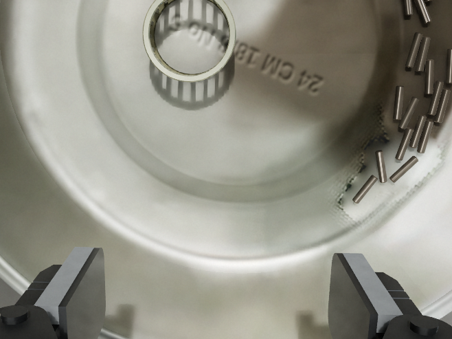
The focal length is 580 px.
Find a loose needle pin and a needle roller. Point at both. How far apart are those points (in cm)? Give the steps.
Loose needle pin: pixel (365, 189), depth ≈ 23.7 cm
Needle roller: pixel (436, 95), depth ≈ 22.7 cm
Gap in the image plane ≈ 4.4 cm
Depth gap = 23.7 − 22.7 = 1.0 cm
Straight-line distance = √(gap in the image plane² + depth gap²) = √(4.4² + 1.0²) = 4.5 cm
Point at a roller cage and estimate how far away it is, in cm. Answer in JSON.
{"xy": [149, 26], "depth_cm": 20.7}
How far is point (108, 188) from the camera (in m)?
0.24
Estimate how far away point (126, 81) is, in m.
0.23
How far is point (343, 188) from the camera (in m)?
0.24
